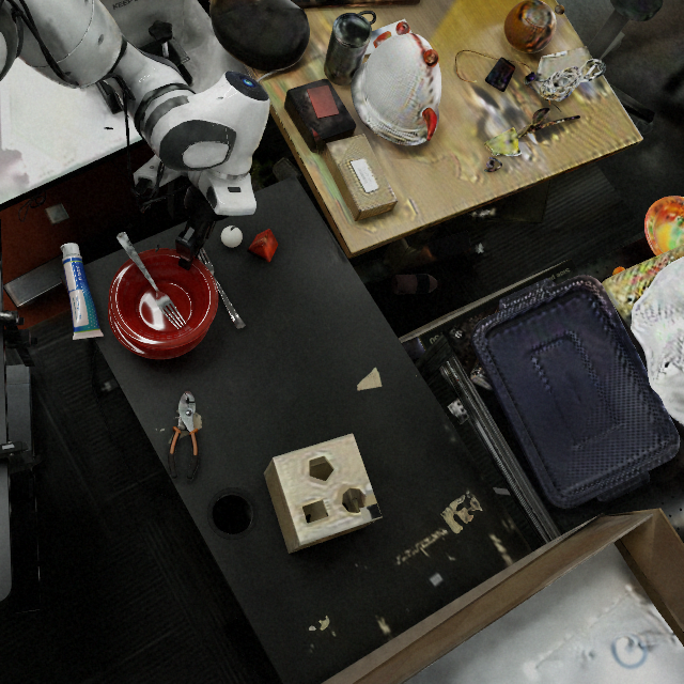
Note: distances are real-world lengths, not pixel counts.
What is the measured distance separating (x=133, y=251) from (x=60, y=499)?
36.98 inches

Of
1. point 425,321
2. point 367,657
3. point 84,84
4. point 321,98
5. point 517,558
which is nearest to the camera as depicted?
point 84,84

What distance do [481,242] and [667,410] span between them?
121.6cm

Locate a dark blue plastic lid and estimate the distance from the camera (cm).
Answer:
(625, 430), 141.1 cm

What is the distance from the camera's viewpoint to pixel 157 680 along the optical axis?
1924mm

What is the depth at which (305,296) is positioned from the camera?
1528 millimetres

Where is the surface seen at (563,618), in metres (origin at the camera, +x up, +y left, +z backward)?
(-0.395, -0.317, -1.151)

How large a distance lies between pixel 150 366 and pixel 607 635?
85.6 centimetres

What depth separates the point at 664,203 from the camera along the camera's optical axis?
1.631m

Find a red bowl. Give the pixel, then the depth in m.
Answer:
(196, 311), 1.376 m

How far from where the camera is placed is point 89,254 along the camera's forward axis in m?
2.196

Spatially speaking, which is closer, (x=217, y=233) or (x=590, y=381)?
(x=590, y=381)

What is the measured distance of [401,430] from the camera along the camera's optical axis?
147.9cm

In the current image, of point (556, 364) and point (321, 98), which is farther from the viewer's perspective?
point (321, 98)

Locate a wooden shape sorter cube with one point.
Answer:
[320,481]

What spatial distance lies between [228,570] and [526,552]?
534mm

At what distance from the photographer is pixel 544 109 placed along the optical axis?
174.1cm

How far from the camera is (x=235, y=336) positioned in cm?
147.3

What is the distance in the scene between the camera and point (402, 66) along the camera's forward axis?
1.488 metres

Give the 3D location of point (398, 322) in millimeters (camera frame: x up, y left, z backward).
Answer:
(58, -164, -2359)
